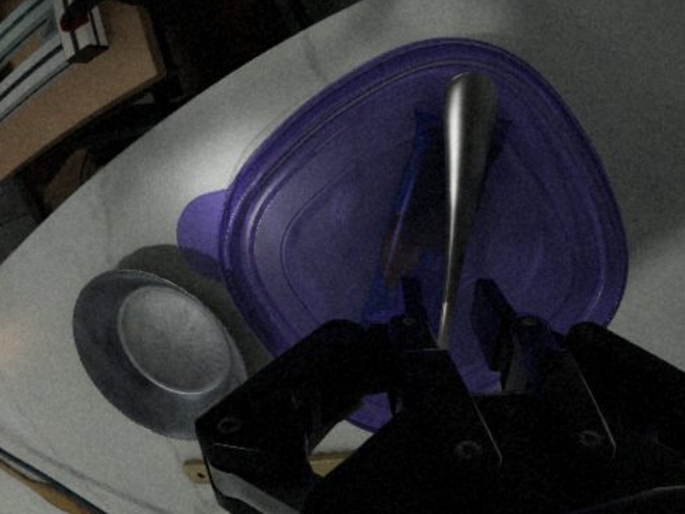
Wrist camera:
From the round metal dish @ (144, 366), how far is the wooden spatula @ (44, 492)? Around 35.9 centimetres, point to point.
Distance of the spot at pixel (575, 71) from the lens? Somewhere near 18.1 centimetres.
Where along the depth axis is the wooden spatula @ (44, 492), counting from the camera? It's roughly 38.3 centimetres from the lens.
whether the spot at pixel (273, 437) is farther from the viewer than the silver fork @ (471, 110) no
How far off is the round metal dish @ (144, 366) from whoever took this picture? I'd estimate 27.5 centimetres.
